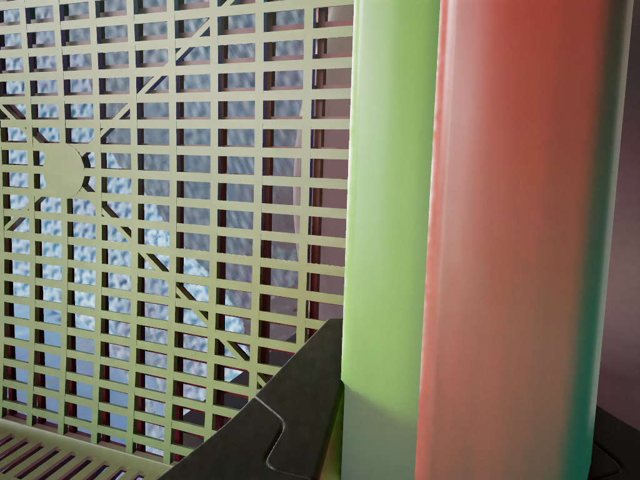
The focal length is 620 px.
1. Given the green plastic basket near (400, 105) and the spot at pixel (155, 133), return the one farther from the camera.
The spot at pixel (155, 133).
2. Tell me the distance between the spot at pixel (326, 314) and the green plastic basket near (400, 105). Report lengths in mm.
186 millimetres.
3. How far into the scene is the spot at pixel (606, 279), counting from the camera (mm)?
57 millimetres.
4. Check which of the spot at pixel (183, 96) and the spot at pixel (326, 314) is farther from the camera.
The spot at pixel (326, 314).
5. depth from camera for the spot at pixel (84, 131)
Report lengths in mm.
540 millimetres.
